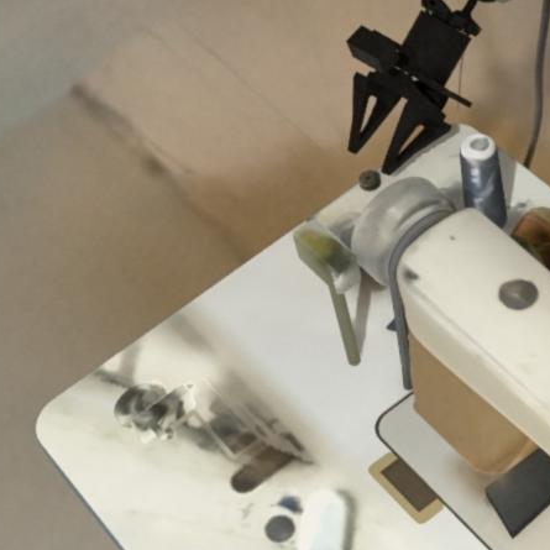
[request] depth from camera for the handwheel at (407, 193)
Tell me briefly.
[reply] About 122 cm from the camera.
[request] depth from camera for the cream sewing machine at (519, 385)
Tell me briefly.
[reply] About 109 cm from the camera.
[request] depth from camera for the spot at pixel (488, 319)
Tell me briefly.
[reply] About 112 cm from the camera.
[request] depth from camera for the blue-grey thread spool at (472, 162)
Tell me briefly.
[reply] About 136 cm from the camera.
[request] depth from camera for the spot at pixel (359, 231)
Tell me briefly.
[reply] About 123 cm from the camera.
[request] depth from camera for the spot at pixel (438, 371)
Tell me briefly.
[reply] About 124 cm from the camera.
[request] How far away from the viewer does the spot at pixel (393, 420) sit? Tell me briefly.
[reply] About 133 cm from the camera.
